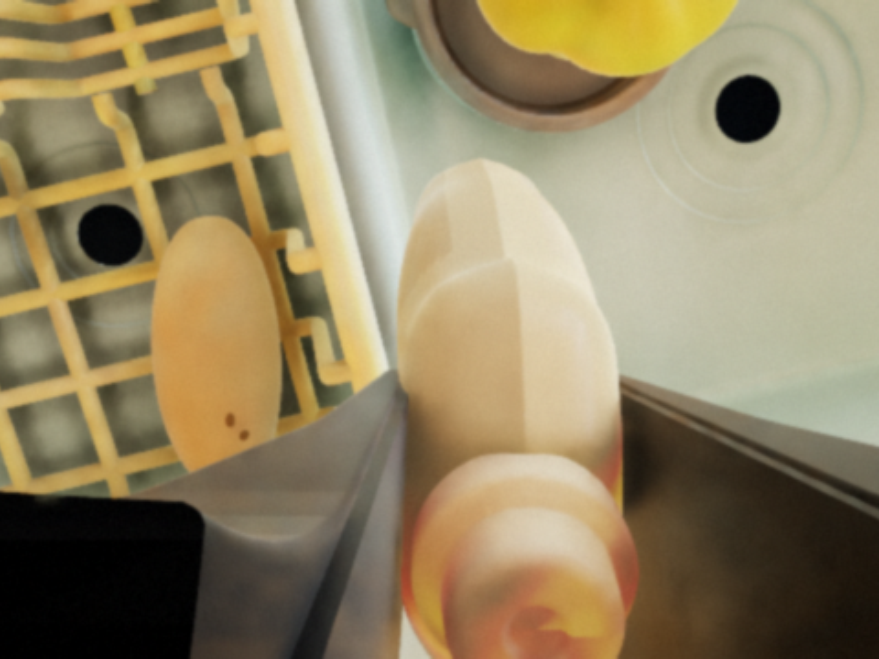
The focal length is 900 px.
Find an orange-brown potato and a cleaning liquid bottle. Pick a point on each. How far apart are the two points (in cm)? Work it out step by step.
Orange-brown potato: at (193, 356), depth ≈ 20.6 cm
Cleaning liquid bottle: at (504, 575), depth ≈ 6.7 cm
Offset in the image plane ≈ 5.8 cm
Depth offset = 20.6 - 6.7 = 13.9 cm
Straight-line distance = √(offset in the image plane² + depth offset²) = √(5.8² + 13.9²) = 15.1 cm
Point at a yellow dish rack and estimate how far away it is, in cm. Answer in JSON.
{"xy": [301, 88], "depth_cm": 17.1}
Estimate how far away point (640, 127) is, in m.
0.243
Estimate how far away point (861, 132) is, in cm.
24.6
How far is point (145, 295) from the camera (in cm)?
24.1
